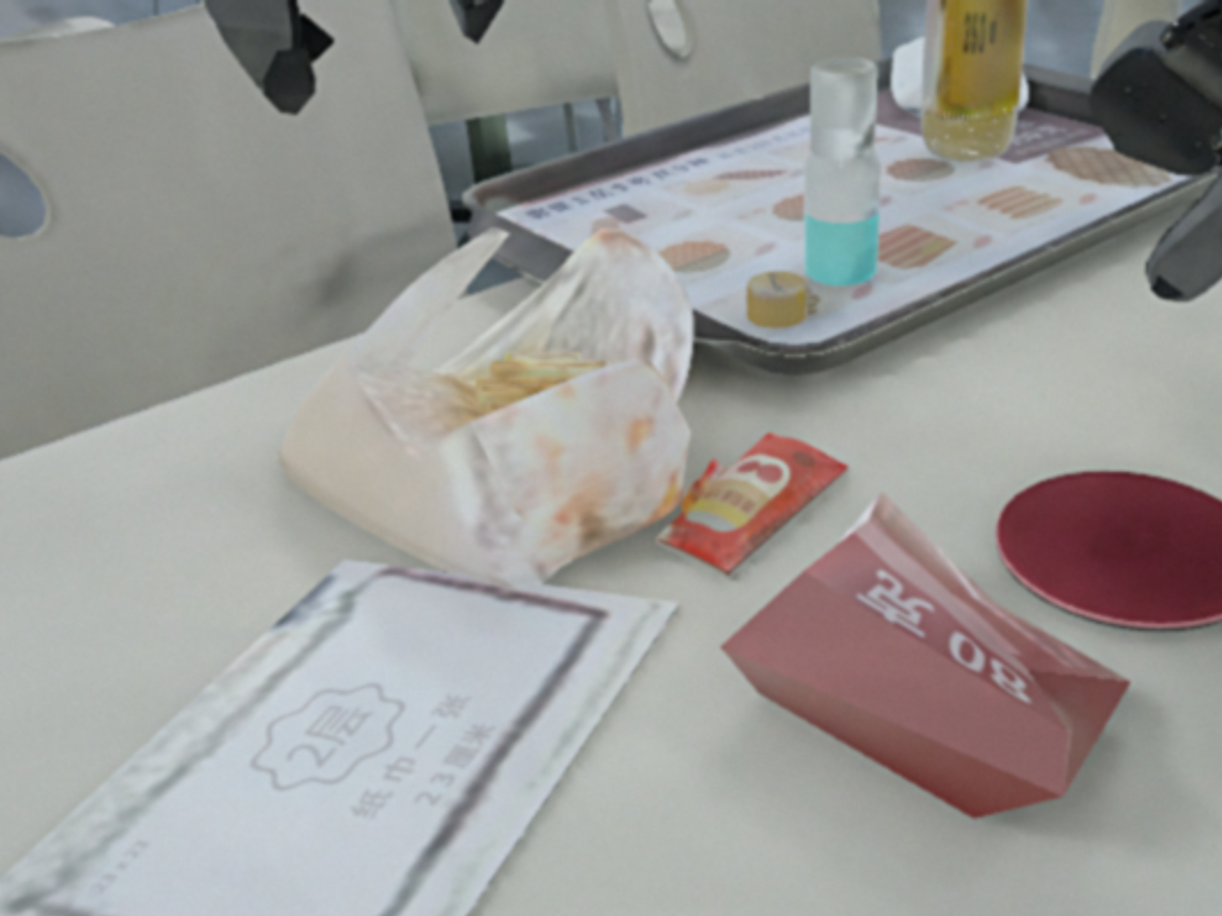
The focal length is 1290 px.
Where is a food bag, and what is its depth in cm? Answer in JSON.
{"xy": [528, 514], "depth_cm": 44.1}
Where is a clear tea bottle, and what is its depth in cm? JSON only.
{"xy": [967, 113], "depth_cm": 75.5}
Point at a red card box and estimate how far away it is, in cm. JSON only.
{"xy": [986, 716], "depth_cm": 33.9}
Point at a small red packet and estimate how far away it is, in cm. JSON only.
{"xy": [778, 472], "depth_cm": 49.0}
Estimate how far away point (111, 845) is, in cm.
36.2
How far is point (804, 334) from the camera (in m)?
0.602
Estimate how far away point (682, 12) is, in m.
1.034
